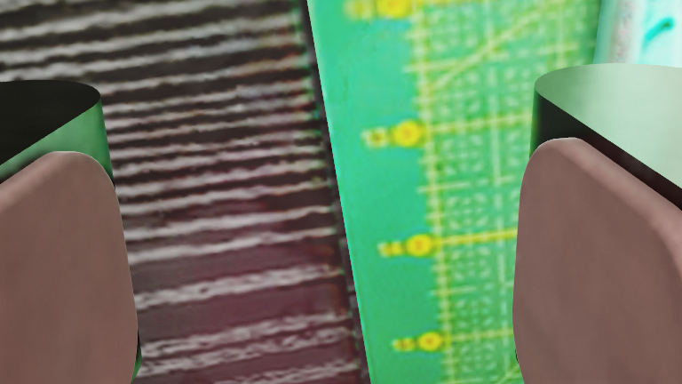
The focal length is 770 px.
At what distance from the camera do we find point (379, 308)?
0.166 meters

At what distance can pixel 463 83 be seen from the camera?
142 millimetres

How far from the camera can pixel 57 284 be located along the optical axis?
6.8cm

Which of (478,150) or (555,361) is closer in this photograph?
(555,361)

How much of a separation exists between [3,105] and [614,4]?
97mm

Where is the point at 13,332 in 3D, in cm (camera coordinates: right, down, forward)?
(-2.6, 1.1, 6.2)

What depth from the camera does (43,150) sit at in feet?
0.227

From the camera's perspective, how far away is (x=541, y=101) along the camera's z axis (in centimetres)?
7.7

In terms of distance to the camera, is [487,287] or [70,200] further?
[487,287]

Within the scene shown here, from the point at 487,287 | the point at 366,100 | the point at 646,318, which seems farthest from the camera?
the point at 487,287

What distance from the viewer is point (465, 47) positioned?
0.456 feet

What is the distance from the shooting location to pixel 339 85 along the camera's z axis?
5.59 inches

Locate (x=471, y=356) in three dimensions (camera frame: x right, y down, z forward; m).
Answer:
(0.029, 0.037, 0.172)

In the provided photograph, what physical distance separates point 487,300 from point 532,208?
0.306 feet

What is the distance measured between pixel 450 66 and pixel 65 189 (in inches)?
3.46

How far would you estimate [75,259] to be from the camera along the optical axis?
0.232 ft

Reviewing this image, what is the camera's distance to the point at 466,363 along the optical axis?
0.568ft

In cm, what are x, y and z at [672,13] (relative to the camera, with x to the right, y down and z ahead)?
(5.4, -2.9, 12.4)

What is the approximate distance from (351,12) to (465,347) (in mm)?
79

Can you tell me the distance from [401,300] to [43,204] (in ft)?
0.358

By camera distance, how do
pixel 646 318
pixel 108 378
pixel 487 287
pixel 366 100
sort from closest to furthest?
1. pixel 646 318
2. pixel 108 378
3. pixel 366 100
4. pixel 487 287

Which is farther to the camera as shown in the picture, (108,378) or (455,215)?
(455,215)

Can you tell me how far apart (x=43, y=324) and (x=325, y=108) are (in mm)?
86
